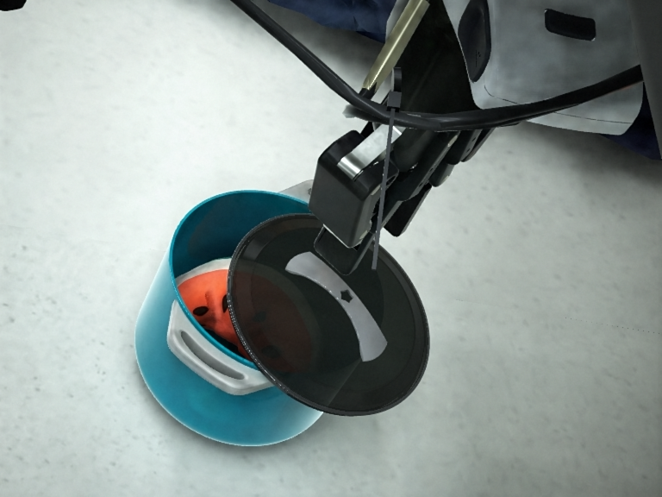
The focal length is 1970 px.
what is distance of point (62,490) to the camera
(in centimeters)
about 95.4 cm

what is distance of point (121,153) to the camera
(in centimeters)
about 109.9 cm

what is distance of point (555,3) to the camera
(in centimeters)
about 74.0 cm

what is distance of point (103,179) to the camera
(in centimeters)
about 108.3 cm

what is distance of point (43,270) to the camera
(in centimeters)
about 103.0 cm

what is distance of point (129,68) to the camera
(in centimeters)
about 114.0 cm

